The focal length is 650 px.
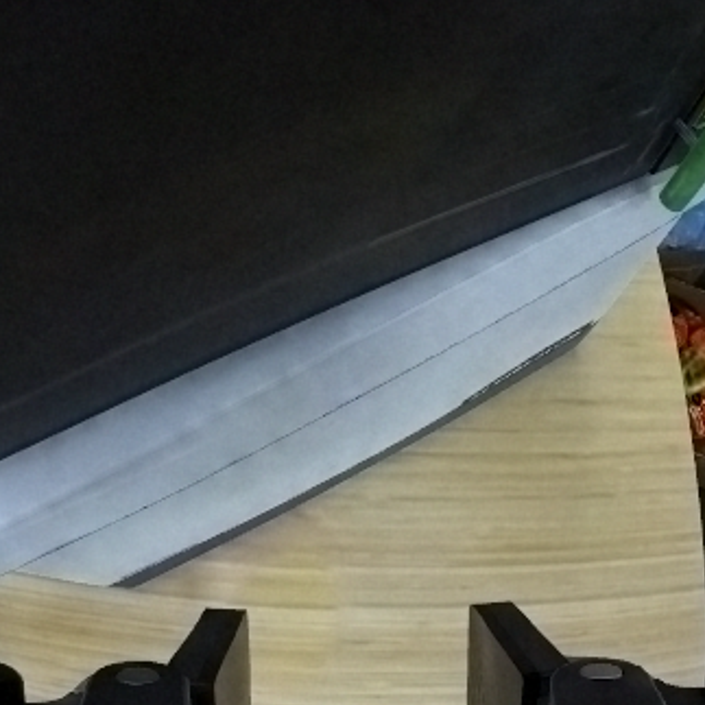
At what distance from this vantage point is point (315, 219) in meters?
0.20

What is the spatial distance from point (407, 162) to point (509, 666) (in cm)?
15.4

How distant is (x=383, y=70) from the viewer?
14.9cm

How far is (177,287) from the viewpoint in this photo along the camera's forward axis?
0.20 metres

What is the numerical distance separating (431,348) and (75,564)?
0.804 feet

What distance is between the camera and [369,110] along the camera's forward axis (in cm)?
16.1

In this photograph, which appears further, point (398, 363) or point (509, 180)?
point (398, 363)

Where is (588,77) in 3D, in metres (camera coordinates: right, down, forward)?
(0.080, -0.092, 0.195)

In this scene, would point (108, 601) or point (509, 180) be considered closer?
point (509, 180)

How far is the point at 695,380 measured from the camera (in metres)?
1.36

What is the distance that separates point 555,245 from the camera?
0.30m

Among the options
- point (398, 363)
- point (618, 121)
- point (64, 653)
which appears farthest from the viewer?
point (64, 653)

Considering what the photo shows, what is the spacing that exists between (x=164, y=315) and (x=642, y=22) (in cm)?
18.6

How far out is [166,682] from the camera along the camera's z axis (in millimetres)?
64

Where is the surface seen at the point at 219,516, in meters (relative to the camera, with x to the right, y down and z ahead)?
(-0.086, 0.107, 0.407)

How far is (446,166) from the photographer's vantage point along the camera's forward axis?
209 mm

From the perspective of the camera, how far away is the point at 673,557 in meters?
0.54

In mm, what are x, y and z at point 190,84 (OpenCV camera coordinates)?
(-34, -56, 124)

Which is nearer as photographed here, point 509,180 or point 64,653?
point 509,180

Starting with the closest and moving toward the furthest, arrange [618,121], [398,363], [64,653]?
[618,121], [398,363], [64,653]

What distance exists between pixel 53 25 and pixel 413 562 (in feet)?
1.68

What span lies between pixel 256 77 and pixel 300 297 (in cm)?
12.2

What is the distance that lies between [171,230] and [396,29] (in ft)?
0.26
